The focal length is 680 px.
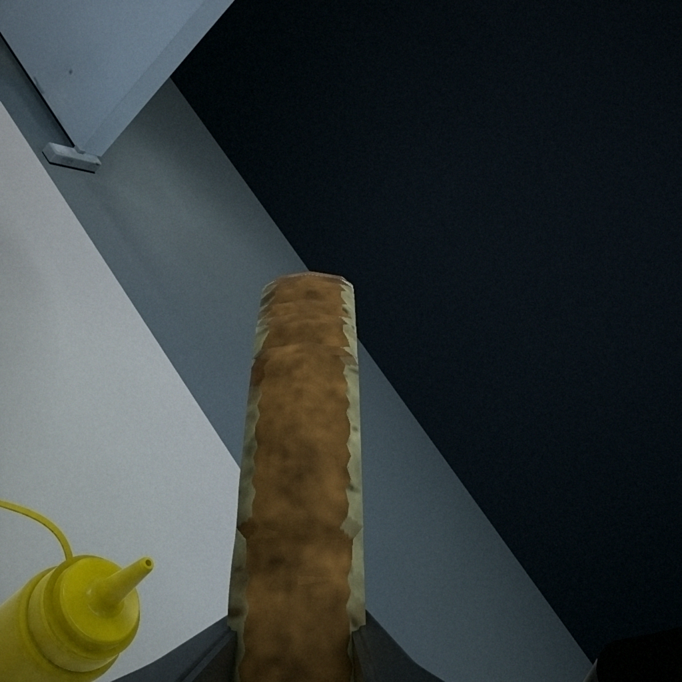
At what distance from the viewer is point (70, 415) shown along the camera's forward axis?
524mm

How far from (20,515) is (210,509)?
6.76 inches

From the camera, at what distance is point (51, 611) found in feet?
0.824

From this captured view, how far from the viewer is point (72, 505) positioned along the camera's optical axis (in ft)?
1.550

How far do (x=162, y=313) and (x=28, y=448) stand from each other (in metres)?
1.604

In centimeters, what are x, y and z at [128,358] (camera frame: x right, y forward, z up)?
(-19.4, 62.0, -1.6)

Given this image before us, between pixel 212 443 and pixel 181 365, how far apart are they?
1.354 metres

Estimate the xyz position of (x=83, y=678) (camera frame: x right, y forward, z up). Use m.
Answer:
(-0.098, 0.258, -0.128)

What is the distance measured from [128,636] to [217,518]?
1.035ft

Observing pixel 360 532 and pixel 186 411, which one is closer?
pixel 360 532

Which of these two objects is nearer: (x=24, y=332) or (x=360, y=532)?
(x=360, y=532)

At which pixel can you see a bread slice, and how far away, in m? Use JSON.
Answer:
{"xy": [282, 568], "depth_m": 0.102}

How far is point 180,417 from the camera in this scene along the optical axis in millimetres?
623

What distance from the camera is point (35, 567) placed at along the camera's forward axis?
1.387 feet

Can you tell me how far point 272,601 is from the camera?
100 millimetres

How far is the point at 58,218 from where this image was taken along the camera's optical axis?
67.4cm

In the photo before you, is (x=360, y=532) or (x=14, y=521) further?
(x=14, y=521)

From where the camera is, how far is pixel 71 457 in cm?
49.9
